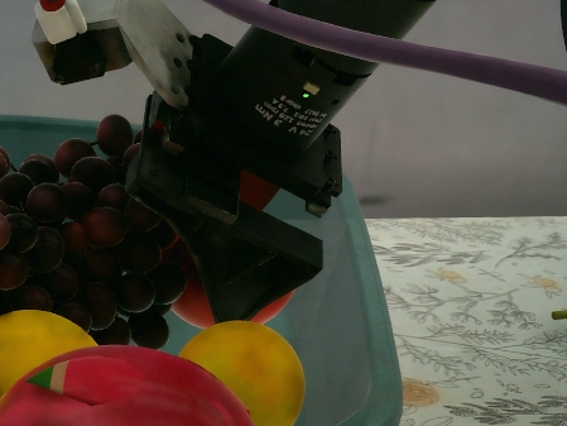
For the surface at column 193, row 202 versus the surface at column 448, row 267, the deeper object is the surface at column 448, row 267.
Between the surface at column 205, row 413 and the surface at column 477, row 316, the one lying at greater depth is the surface at column 477, row 316.
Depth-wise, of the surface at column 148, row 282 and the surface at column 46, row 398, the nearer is the surface at column 46, row 398.
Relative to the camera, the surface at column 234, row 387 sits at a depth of 612 millimeters.
